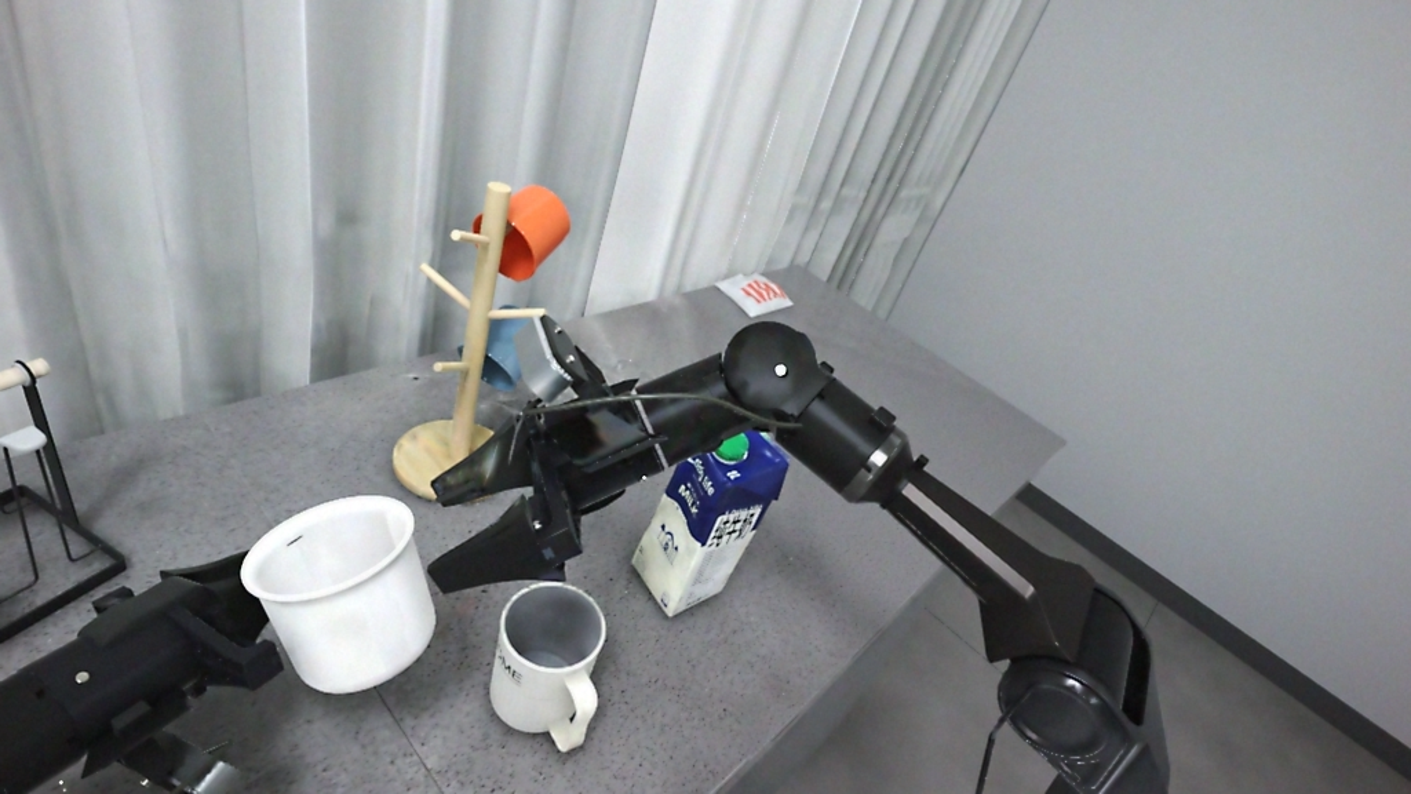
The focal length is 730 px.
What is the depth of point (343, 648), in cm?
42.8
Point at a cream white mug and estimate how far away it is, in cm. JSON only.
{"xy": [542, 651], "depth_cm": 65.8}
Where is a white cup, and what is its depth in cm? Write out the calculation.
Location: (325, 561)
Edges: (305, 511), (401, 671)
Apparent span = sqrt((401 - 305)**2 + (671 - 511)**2) = 187 px
Real span ~ 12.2 cm
Depth = focal length * real span / apparent span = 730 * 12.2 / 187 = 47.6 cm
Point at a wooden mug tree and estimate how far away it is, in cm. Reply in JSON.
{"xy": [418, 451], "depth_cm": 79.5}
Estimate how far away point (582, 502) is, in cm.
45.3
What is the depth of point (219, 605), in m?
0.43
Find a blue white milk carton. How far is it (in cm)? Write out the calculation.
Location: (699, 554)
Edges: (664, 491), (748, 544)
Apparent span = sqrt((748 - 664)**2 + (544 - 491)**2) = 99 px
Real span ~ 10.1 cm
Depth = focal length * real span / apparent span = 730 * 10.1 / 99 = 74.5 cm
